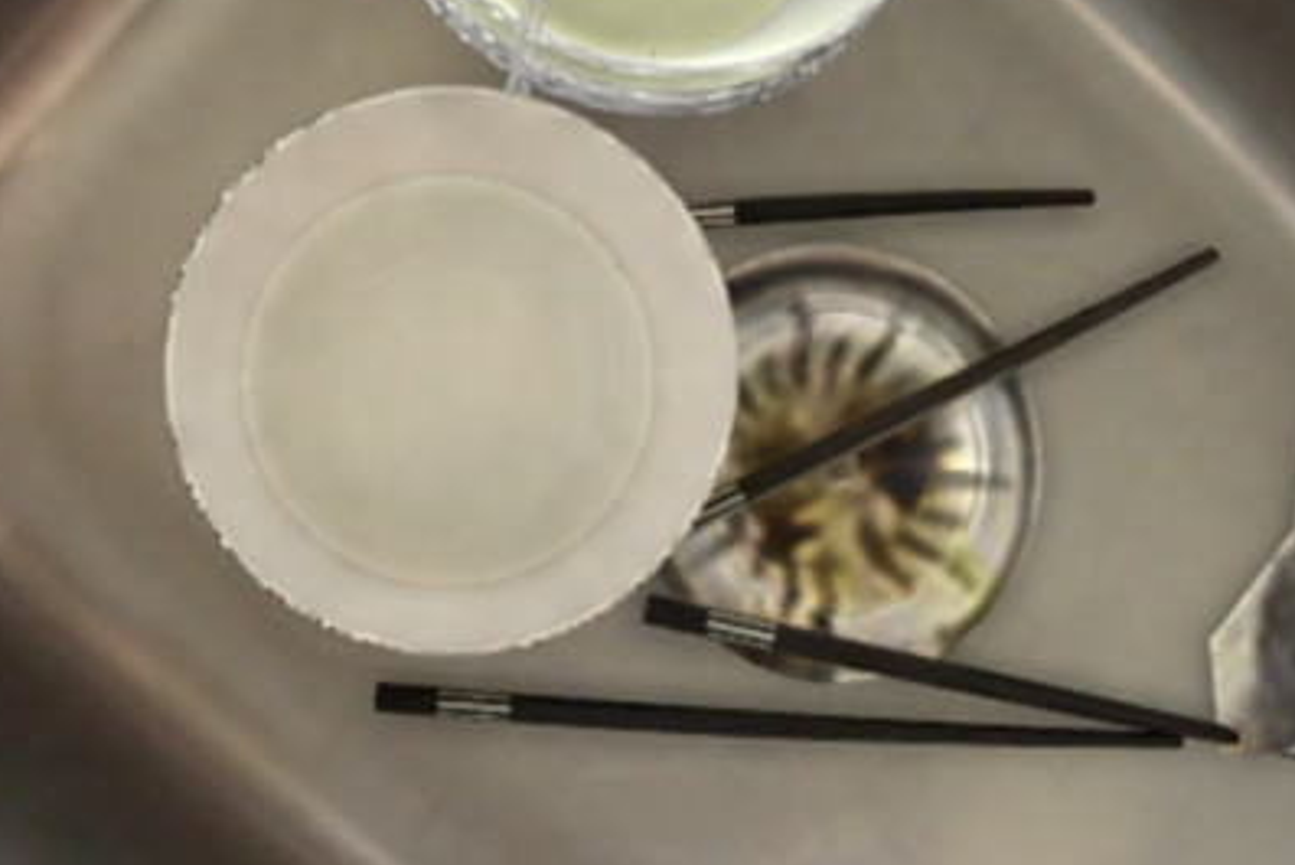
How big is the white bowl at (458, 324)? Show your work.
True span: about 12.5 cm
Opposite edges: (163, 370), (737, 370)
Span in pixels = 737 - 163 = 574 px
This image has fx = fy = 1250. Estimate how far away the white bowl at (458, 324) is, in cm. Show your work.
Distance = focal length * true span / span in pixels = 1250 * 12.5 / 574 = 27.2 cm
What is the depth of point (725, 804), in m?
0.326
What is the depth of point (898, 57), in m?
0.327
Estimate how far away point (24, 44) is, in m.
0.295
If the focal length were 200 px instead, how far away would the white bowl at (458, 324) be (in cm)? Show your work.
Distance = focal length * true span / span in pixels = 200 * 12.5 / 574 = 4.4 cm
